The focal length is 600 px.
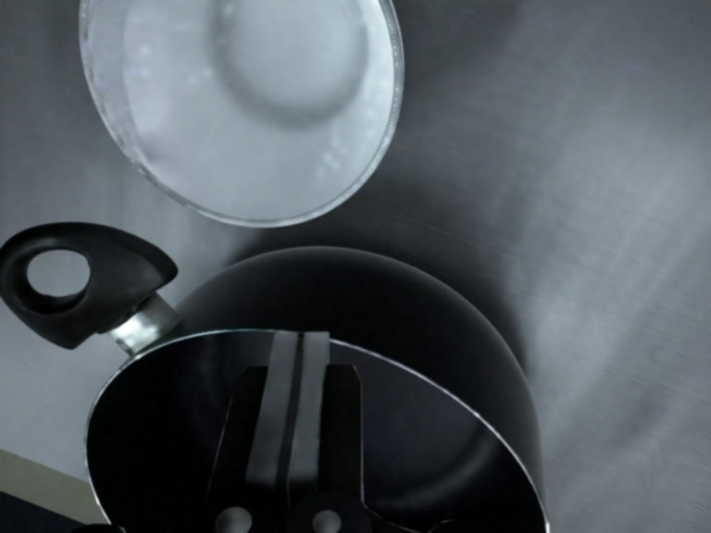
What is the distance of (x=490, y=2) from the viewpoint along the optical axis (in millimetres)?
269

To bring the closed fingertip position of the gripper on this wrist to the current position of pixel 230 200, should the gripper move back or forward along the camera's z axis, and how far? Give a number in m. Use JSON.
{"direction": "forward", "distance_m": 0.146}

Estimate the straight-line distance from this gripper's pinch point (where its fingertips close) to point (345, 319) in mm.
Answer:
132

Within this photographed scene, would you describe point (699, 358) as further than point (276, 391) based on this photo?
Yes

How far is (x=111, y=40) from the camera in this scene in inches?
9.82

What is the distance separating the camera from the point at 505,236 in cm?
32.2

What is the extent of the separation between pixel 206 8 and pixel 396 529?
0.870 feet

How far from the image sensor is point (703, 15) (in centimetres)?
25.4

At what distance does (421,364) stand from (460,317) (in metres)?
0.053

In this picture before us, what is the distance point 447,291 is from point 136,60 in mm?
184

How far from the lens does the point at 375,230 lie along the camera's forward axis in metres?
0.337

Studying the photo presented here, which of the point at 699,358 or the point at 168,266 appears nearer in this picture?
the point at 168,266

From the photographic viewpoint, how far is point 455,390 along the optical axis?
25.0cm

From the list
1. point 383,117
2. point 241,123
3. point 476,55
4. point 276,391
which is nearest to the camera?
point 276,391

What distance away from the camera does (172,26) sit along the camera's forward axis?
0.903 ft

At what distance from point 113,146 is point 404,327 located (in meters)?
0.204

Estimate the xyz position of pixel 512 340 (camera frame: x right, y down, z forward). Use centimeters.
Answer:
(9.2, 4.4, 35.4)

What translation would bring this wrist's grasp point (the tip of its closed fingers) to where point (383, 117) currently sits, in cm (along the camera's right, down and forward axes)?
(2.2, -8.0, 11.5)

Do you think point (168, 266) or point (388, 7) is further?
point (168, 266)

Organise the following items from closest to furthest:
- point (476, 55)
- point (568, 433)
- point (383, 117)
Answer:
point (383, 117), point (476, 55), point (568, 433)

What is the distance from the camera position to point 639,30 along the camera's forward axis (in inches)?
10.33

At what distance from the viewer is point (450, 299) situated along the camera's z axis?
30.5 centimetres

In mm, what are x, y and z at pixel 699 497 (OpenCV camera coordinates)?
(218, 147, 381)

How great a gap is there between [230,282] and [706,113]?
23.7 centimetres

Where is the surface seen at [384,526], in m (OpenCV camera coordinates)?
(0.004, 0.038, 0.088)

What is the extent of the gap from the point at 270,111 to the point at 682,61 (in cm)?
19.3

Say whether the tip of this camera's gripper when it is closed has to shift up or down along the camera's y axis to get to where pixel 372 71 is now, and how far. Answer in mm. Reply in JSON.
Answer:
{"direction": "up", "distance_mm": 109}
